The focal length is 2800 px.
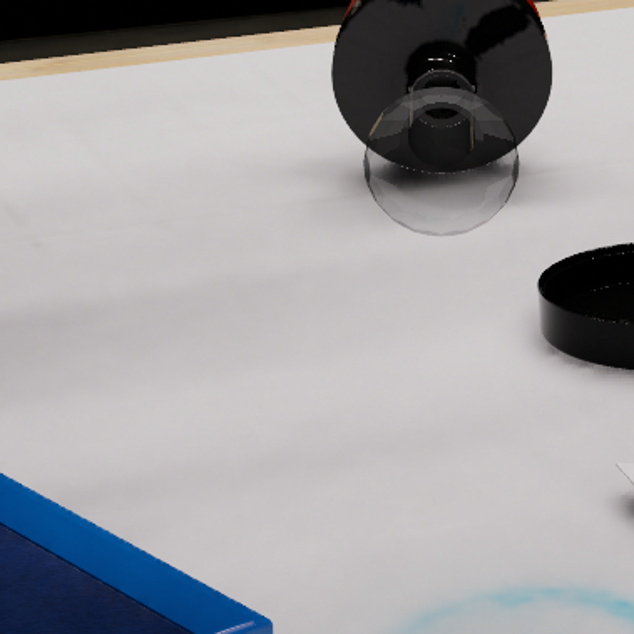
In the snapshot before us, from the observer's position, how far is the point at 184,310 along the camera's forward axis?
585mm

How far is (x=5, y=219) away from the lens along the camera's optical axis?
651 millimetres

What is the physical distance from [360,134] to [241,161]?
3.8 centimetres

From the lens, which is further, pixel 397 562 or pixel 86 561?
pixel 397 562

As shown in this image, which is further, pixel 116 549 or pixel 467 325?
pixel 467 325

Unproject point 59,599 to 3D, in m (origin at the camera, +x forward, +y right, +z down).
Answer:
(0.418, -0.038, 0.042)

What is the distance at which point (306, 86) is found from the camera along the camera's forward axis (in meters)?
0.755

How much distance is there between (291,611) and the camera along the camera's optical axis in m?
0.443

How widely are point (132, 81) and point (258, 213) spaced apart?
0.436 ft

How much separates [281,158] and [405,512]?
225 mm

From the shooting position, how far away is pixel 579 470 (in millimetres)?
492

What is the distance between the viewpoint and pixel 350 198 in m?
0.655

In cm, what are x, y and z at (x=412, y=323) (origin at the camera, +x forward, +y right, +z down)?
(57.0, 1.9, 0.1)

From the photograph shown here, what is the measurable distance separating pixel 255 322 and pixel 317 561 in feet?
0.399

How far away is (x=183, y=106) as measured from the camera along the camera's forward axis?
74.1 cm

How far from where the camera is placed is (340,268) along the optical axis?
60.6 cm

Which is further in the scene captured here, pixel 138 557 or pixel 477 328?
pixel 477 328
